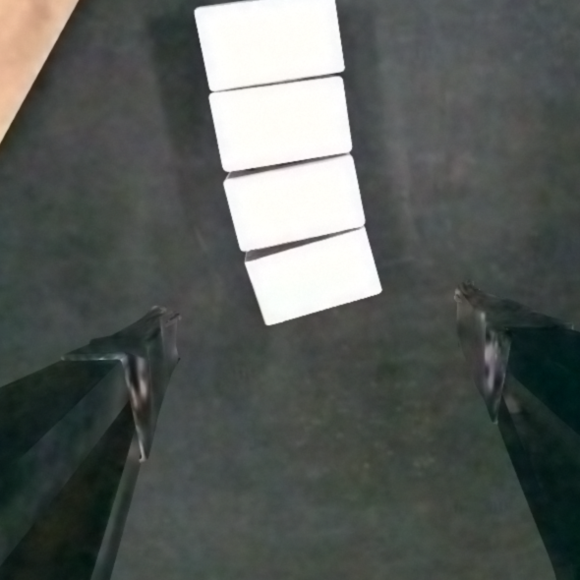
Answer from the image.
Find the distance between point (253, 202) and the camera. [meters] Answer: 0.184 m
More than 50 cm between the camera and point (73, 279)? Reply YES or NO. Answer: NO
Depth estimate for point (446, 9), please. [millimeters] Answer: 201 mm
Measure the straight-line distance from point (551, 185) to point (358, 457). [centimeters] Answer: 12.7 cm
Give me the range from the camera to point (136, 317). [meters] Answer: 0.235 m
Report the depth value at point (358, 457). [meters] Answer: 0.257 m
